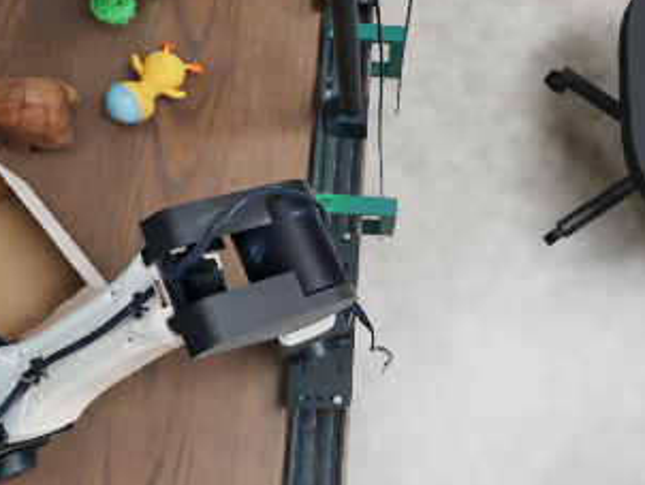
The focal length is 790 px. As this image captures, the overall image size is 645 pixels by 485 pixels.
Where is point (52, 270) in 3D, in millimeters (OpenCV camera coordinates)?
(-308, 29, 985)

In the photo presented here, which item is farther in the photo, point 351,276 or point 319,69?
point 319,69

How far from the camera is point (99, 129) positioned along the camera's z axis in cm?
102.0

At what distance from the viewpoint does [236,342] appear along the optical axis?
19.67 inches

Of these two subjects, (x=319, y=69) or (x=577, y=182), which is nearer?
(x=319, y=69)

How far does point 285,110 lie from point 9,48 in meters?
0.351

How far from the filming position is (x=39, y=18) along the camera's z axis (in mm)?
1054

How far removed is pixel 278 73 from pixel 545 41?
100.2 cm

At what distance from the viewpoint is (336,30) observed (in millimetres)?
728

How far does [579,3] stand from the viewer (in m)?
1.807

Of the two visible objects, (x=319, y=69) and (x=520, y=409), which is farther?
(x=520, y=409)

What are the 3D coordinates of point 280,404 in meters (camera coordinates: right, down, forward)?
(-0.044, 0.184, 0.941)

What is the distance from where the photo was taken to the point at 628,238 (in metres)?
1.688

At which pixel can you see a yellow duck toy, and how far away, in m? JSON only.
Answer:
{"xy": [159, 65], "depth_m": 0.979}

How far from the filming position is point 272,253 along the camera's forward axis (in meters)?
0.525

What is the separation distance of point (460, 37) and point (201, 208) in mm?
1439

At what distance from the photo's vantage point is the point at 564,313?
5.467 ft

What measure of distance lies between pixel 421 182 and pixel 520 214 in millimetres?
232

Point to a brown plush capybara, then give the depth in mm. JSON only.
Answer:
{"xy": [41, 103], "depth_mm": 950}
